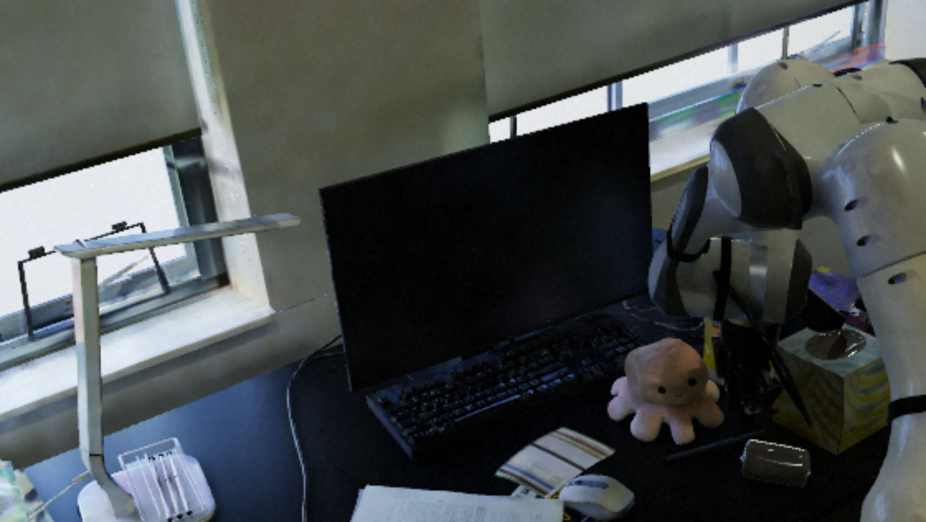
Prompt: How wide does the white mouse at (580, 493) measure (cm)?
Response: about 6 centimetres

Prompt: Figure out the length of the white mouse at (580, 493). I need it in cm.
Response: about 9 centimetres

Prompt: How long would a straight line from the black keyboard at (570, 362) to the black computer monitor at (543, 207) be (cm)?
Response: about 26 centimetres

